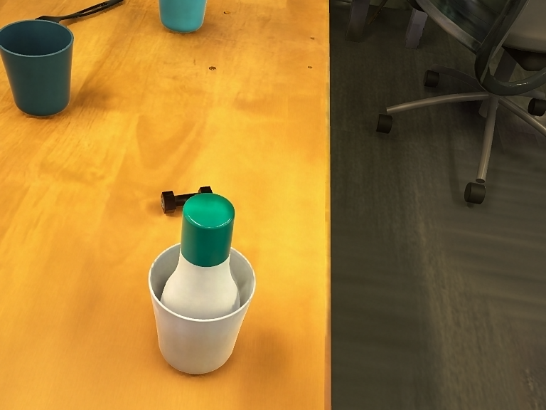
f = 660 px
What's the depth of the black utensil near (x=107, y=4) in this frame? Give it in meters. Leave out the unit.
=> 0.927
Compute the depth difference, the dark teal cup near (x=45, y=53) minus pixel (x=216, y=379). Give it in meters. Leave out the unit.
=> 0.223
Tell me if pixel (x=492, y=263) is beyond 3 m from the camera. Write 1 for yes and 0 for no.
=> 0
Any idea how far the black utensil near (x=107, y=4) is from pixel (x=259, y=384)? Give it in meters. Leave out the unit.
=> 0.630
